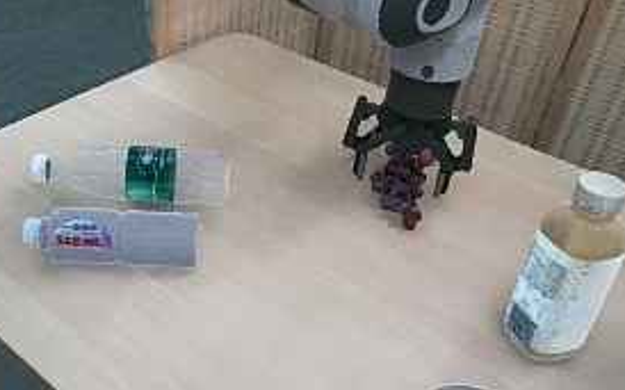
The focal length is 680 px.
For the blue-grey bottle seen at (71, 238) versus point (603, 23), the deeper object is point (603, 23).
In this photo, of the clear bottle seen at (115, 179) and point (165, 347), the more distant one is the clear bottle seen at (115, 179).
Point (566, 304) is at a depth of 62.4 cm.
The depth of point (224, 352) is 62.4 cm.
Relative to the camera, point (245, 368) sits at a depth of 61.3 cm.
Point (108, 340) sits 61.3 cm from the camera.
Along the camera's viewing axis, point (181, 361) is 60.8 cm out.
